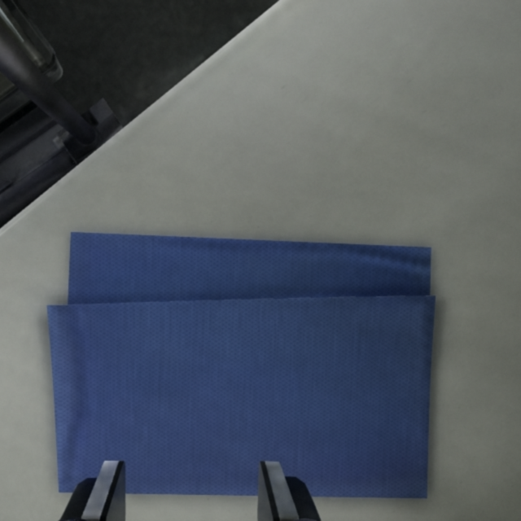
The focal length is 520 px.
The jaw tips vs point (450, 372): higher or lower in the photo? Lower
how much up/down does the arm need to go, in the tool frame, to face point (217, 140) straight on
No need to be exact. Up: 5 inches
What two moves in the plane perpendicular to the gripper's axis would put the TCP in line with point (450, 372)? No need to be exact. Right: 5 inches and up: 0 inches
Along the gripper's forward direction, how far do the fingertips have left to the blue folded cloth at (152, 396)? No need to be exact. ~4 inches
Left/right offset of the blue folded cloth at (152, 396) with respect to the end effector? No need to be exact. Left: 1 inch
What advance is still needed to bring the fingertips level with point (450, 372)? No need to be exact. ~4 inches
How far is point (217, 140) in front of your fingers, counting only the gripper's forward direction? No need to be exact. ~4 inches
